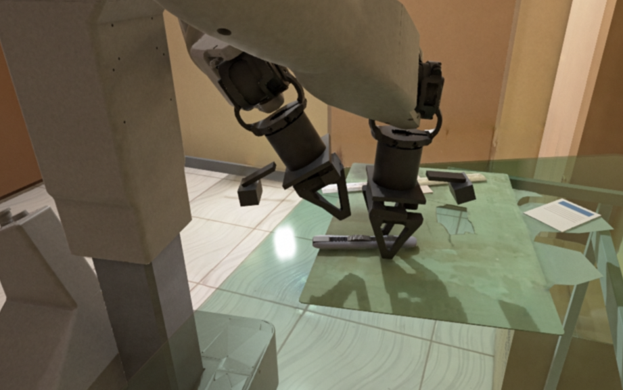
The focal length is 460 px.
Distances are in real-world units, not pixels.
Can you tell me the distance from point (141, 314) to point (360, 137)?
1641mm

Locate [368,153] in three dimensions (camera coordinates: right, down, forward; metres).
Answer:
(0.297, -0.214, 2.357)

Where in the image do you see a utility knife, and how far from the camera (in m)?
(358,240), 0.630 m

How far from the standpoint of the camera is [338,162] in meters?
0.59

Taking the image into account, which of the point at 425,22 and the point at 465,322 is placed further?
the point at 425,22

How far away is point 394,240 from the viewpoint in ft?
2.10

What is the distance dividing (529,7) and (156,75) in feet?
5.38

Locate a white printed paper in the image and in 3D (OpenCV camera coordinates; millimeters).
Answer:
(558,209), at (403, 24, 725)

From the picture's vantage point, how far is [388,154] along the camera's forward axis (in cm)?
54.9

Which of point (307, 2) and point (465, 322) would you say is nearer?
point (307, 2)

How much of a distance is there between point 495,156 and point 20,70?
191.8 centimetres

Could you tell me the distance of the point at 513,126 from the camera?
2028mm

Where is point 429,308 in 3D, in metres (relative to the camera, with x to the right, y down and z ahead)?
(0.136, 0.130, 0.518)

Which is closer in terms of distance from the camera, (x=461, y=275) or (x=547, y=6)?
(x=461, y=275)

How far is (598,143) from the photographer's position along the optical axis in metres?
1.21

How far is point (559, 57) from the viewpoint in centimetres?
184.7

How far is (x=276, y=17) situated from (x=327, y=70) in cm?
8.9

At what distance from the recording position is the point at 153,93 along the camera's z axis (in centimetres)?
77.2

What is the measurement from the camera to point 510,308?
0.51 metres
